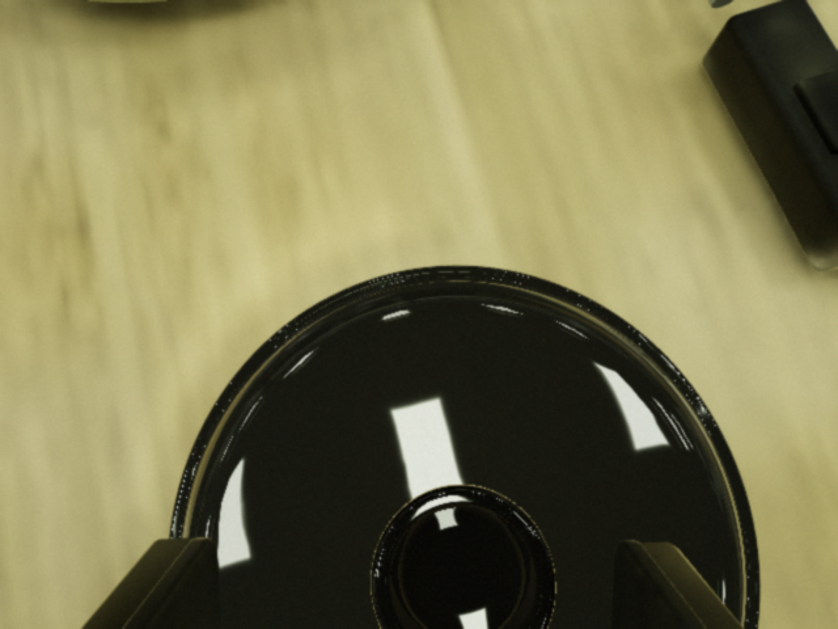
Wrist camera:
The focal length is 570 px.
Distance and direction, both horizontal and vertical, from the gripper's aim to point (53, 126) (inches)? A rough figure will do. Number only. Count left and up as positive.
4, 3

Is point (836, 515) to your left, gripper-wise? Answer yes or no.
no

Estimate the distance from the camera to point (836, 515). [inches] A rough figure will do. Number only.
5

What do the fingertips have to move, sideways, up/down and forward/back, to reach point (553, 165) (inches)? A rough figure will do. Number only. Use signs: + is left and up and forward.
-1, 2, 3

Work out how far point (53, 126) is from the camera's viewpoint. [inches] A rough figure will do. Number only.
6

